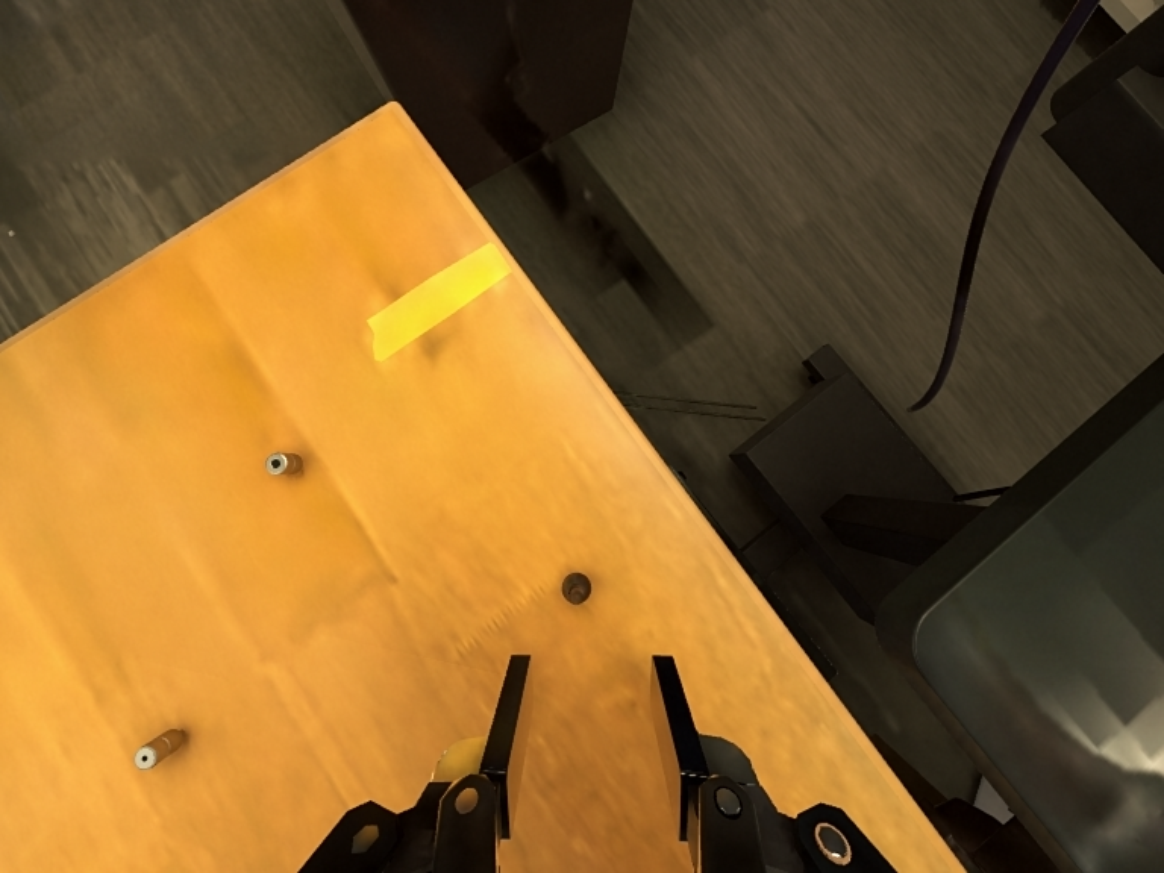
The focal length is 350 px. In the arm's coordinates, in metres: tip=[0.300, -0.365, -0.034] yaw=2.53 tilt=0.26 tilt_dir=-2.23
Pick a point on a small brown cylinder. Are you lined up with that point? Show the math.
Small brown cylinder: at (156, 754)
Spot straight below the gripper: (587, 610)
Offset right in the picture ≈ -0.197 m
Offset up in the picture ≈ -0.057 m
Picture right, in the arm's axes = (cos(yaw), sin(yaw)) = (cos(2.53), sin(2.53)) = (-0.819, 0.574)
Picture up, in the arm's axes = (-sin(yaw), cos(yaw)) = (-0.574, -0.819)
Move = offset right × picture right + offset up × picture up = -0.197 × (-0.819, 0.574) + (-0.057) × (-0.574, -0.819) = (0.194, -0.066) m
New position = tip + move = (0.300, -0.365) + (0.194, -0.066) = (0.494, -0.431) m
Length of the move = √(0.194² + (-0.066)²) = 0.205 m
Lined up (within 0.02 m)? 0.205 ≥ 0.02, so no
